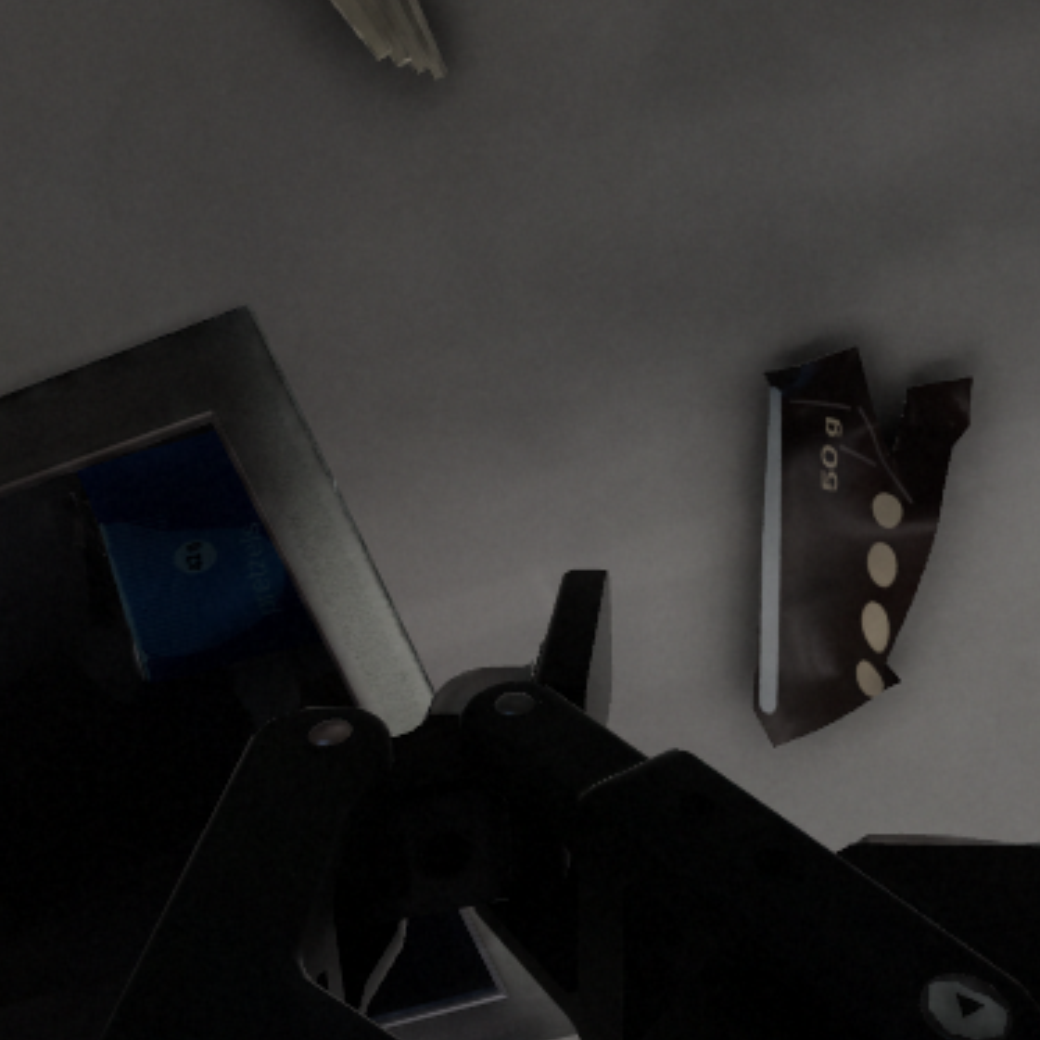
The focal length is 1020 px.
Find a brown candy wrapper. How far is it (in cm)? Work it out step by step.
Pixel: (813, 602)
Edges: (762, 545), (931, 552)
Apparent size = √((931 - 762)² + (552 - 545)²) = 169 px
Real size ≈ 3.2 cm
Distance = focal length · real size / apparent size = 1020 · 3.2 / 169 = 19.3 cm
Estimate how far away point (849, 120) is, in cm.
18.0
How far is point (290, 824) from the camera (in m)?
0.091
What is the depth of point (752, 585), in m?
0.210
